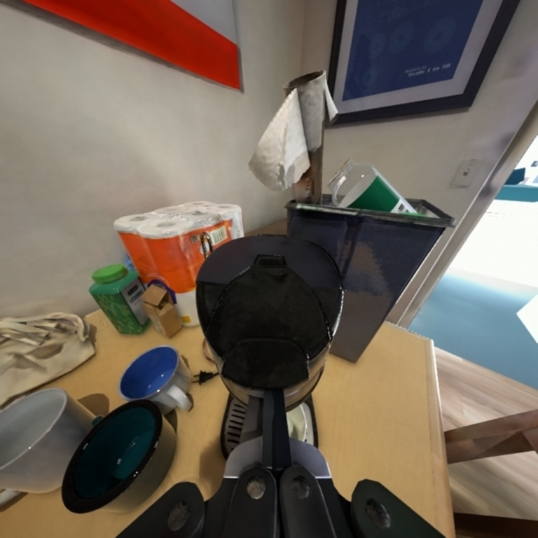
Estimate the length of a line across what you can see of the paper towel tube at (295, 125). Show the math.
Real size ≈ 14.0 cm
Opposite edges: (283, 190), (306, 74)
Size in the image = √((306 − 283)² + (190 − 74)²) = 118 px
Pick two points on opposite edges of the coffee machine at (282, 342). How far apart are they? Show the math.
Real size ≈ 8.6 cm
Opposite edges: (210, 352), (334, 335)
Size in the image = √((334 − 210)² + (352 − 335)²) = 125 px
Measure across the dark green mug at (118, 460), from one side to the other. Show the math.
Real size ≈ 12.9 cm
Opposite edges: (82, 440), (161, 484)
Size in the image = √((161 − 82)² + (484 − 440)²) = 90 px
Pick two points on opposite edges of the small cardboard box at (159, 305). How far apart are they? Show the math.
Real size ≈ 15.1 cm
Opposite edges: (148, 288), (177, 334)
Size in the image = √((177 − 148)² + (334 − 288)²) = 54 px
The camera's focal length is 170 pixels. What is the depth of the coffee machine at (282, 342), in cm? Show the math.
Depth = focal length × real size / size in the image = 170 × 8.6 / 125 = 11.7 cm
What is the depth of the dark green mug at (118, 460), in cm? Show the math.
Depth = focal length × real size / size in the image = 170 × 12.9 / 90 = 24.4 cm
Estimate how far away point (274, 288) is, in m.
0.153
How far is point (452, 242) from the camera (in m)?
0.882
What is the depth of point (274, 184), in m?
0.186
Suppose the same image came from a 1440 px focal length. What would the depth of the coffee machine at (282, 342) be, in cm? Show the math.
Depth = focal length × real size / size in the image = 1440 × 8.6 / 125 = 99.1 cm
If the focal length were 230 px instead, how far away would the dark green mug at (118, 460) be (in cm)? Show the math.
Depth = focal length × real size / size in the image = 230 × 12.9 / 90 = 33.0 cm
